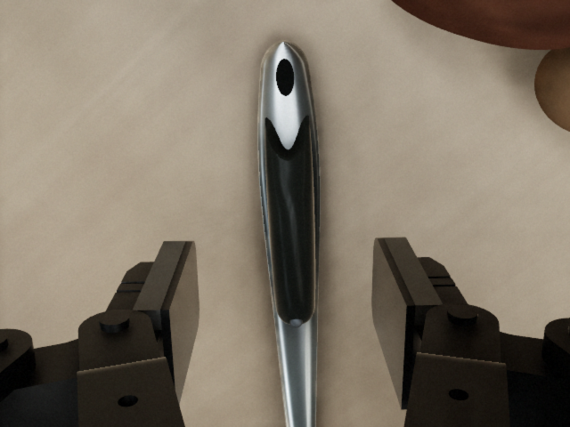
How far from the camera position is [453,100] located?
223 millimetres

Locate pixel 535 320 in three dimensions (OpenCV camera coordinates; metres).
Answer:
(0.092, 0.039, 0.250)

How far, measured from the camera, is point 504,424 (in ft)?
0.262

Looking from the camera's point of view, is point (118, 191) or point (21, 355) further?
point (118, 191)

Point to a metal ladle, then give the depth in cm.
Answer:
(292, 257), 22.1 cm

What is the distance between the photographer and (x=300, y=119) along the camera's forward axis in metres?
0.218

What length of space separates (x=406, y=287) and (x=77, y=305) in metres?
0.156

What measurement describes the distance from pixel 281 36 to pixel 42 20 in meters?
0.076

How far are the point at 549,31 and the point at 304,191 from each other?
9.8 cm

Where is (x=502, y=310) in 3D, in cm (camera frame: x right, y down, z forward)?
(8.0, 3.5, 24.8)

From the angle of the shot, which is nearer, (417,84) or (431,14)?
(431,14)

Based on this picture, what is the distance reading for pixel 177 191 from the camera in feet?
0.765

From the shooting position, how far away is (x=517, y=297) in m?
0.247

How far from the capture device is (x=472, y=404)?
0.274 feet

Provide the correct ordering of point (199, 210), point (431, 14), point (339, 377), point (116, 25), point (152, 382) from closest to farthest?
point (152, 382), point (431, 14), point (116, 25), point (199, 210), point (339, 377)

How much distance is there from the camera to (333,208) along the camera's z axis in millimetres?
235

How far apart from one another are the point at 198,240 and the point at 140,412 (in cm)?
15.7

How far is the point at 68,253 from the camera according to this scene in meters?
0.241
